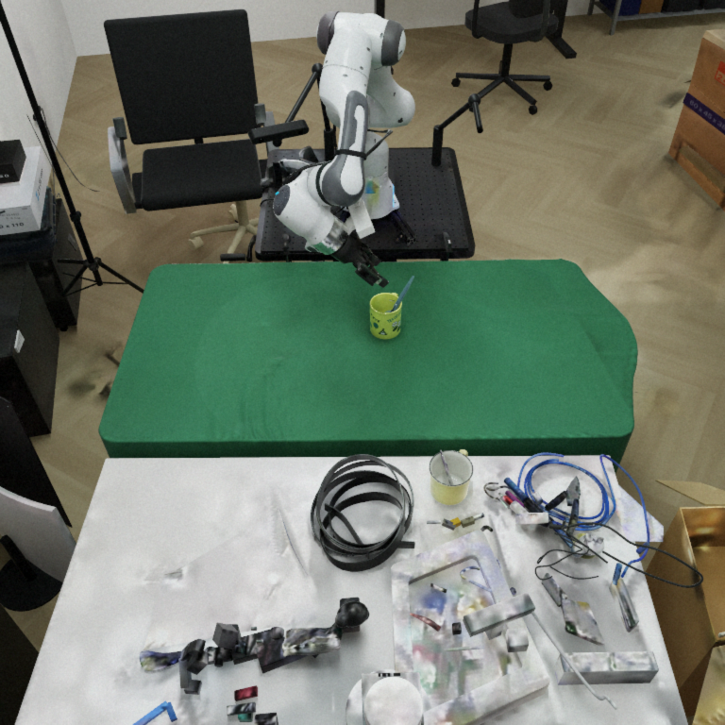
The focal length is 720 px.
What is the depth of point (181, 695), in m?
1.33
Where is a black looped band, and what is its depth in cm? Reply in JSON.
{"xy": [359, 567], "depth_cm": 148.7}
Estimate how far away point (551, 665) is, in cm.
136.1
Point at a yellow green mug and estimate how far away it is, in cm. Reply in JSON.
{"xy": [392, 325], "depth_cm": 192.6}
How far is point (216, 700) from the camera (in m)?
1.32
